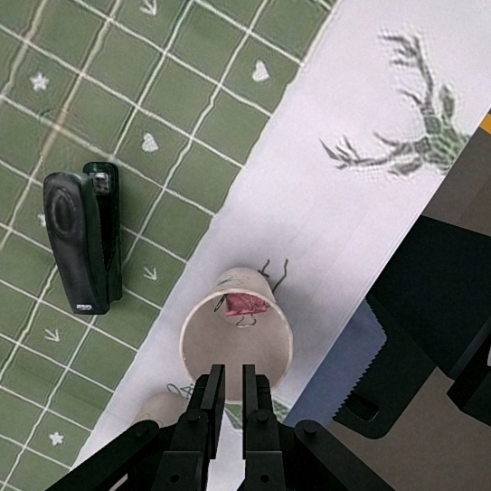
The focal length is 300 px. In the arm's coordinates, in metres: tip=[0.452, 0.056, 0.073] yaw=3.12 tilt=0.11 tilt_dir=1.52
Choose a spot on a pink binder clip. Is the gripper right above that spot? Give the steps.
Pink binder clip: pixel (249, 304)
Going straight down, the gripper lands at: (240, 303)
Offset right in the picture: about 0.008 m
Offset up in the picture: about 0.001 m
Picture right, in the arm's axes = (cos(yaw), sin(yaw)) = (cos(3.12), sin(3.12)) = (-1.000, 0.022)
Picture up, in the arm's axes = (-sin(yaw), cos(yaw)) = (-0.022, -1.000)
Move = offset right * picture right + offset up * picture up = 0.008 * (-1.000, 0.022) + 0.001 * (-0.022, -1.000) = (-0.008, -0.001) m
Goal = tip + move = (0.452, 0.056) + (-0.008, -0.001) = (0.444, 0.055) m
Length of the move = sqrt((-0.008)^2 + (-0.001)^2) = 0.008 m
Lined up (within 0.02 m)? 0.008 < 0.02, so yes
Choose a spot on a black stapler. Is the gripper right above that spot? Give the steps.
Black stapler: pixel (85, 195)
Going straight down, the gripper lands at: (240, 303)
Offset right in the picture: about -0.104 m
Offset up in the picture: about 0.096 m
Picture right, in the arm's axes = (cos(yaw), sin(yaw)) = (cos(3.12), sin(3.12)) = (-1.000, 0.022)
Picture up, in the arm's axes = (-sin(yaw), cos(yaw)) = (-0.022, -1.000)
Move = offset right * picture right + offset up * picture up = -0.104 * (-1.000, 0.022) + 0.096 * (-0.022, -1.000) = (0.102, -0.098) m
Goal = tip + move = (0.452, 0.056) + (0.102, -0.098) = (0.554, -0.042) m
Length of the move = sqrt(0.102^2 + (-0.098)^2) = 0.141 m
Lined up (within 0.02 m)? 0.141 >= 0.02, so no
